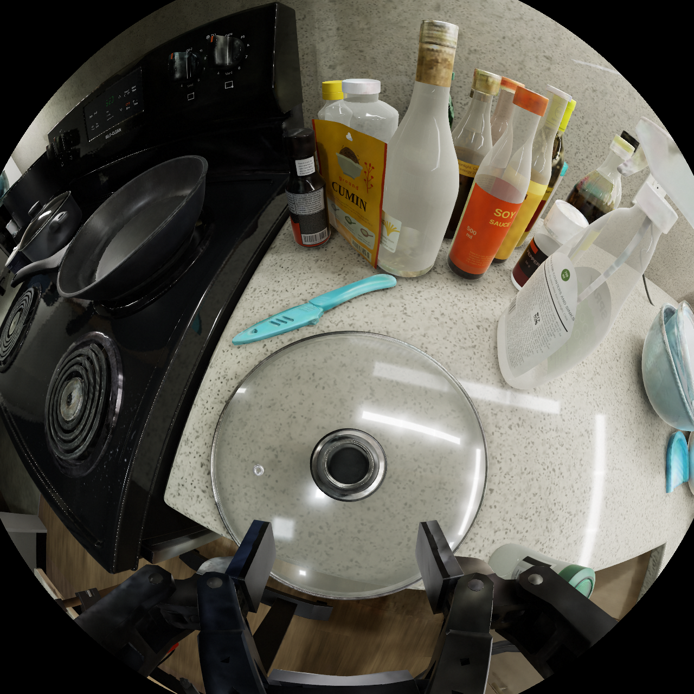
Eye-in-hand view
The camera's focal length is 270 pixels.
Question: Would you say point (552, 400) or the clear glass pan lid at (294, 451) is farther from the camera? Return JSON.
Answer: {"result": "point (552, 400)"}

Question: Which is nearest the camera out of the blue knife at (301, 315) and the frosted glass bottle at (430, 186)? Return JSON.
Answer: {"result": "frosted glass bottle"}

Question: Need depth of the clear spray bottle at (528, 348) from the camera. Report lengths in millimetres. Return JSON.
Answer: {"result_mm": 208}

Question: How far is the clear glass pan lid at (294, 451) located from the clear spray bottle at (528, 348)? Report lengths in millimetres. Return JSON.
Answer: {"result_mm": 229}

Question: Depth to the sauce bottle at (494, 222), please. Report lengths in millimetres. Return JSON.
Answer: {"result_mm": 229}

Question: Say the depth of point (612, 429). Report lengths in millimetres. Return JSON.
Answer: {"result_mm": 221}

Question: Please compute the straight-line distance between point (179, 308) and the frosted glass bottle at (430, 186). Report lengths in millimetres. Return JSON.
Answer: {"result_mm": 281}

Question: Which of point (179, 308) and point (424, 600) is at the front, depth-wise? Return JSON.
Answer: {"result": "point (179, 308)"}

